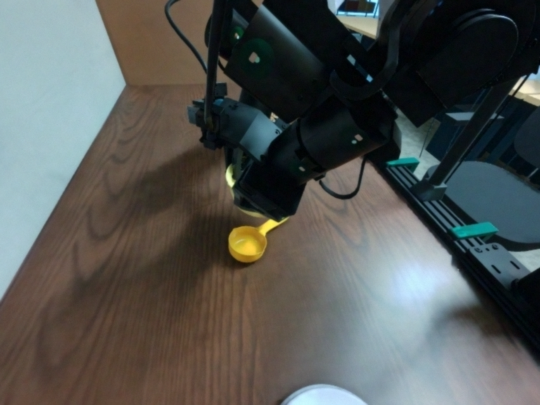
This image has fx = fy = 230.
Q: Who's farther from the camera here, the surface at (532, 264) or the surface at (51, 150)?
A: From the camera's viewpoint, the farther of the surface at (532, 264) and the surface at (51, 150) is the surface at (532, 264).
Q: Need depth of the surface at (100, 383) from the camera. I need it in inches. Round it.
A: The camera sees the surface at (100, 383) at a depth of 11 inches.
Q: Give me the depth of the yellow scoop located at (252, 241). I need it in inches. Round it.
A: From the lens, the yellow scoop located at (252, 241) is about 17 inches away.
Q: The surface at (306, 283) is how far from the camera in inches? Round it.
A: The surface at (306, 283) has a depth from the camera of 15 inches.
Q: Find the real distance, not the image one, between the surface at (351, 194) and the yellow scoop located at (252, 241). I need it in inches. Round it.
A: Between the surface at (351, 194) and the yellow scoop located at (252, 241), the distance is 9 inches.
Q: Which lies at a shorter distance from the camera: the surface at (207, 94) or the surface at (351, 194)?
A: Depth-wise, of the surface at (207, 94) and the surface at (351, 194), the nearer is the surface at (207, 94).
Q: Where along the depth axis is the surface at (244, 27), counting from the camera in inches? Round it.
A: The camera's distance to the surface at (244, 27) comes out to 11 inches.
